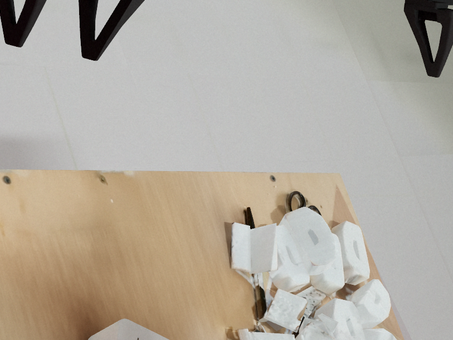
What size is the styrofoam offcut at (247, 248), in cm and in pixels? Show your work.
Real span ≈ 4.8 cm
Endpoints: (231, 248), (277, 248)
Span in the image = 277 − 231 = 46 px
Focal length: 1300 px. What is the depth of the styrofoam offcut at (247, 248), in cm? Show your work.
Depth = focal length × real span / span in the image = 1300 × 4.8 / 46 = 135.7 cm
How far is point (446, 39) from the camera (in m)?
1.34
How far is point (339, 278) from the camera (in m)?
1.45
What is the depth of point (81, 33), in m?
1.01
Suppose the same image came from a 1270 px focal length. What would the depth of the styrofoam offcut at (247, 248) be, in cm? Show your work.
Depth = focal length × real span / span in the image = 1270 × 4.8 / 46 = 132.5 cm
